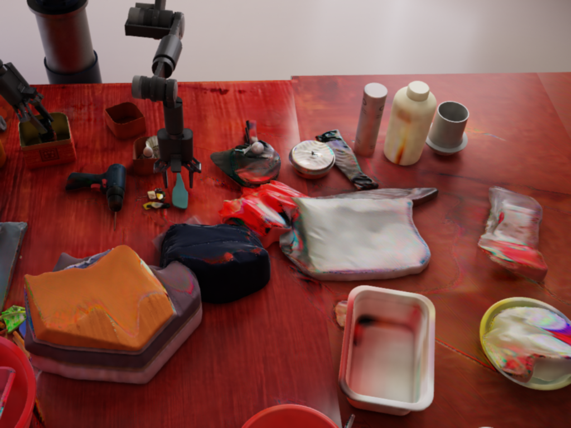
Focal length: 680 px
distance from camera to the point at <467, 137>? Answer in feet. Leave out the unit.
7.1
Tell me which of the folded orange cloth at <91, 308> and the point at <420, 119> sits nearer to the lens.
folded orange cloth at <91, 308>
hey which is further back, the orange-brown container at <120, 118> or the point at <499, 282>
orange-brown container at <120, 118>
